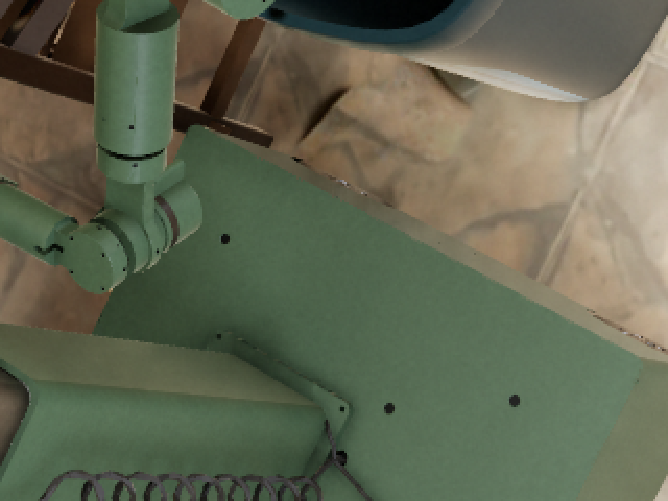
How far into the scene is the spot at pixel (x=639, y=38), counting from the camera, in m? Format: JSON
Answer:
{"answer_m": 2.25}
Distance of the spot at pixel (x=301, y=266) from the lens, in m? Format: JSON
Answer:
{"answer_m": 2.11}
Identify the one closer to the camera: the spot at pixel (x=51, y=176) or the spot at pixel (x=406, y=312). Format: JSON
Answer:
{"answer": "spot at pixel (x=406, y=312)"}
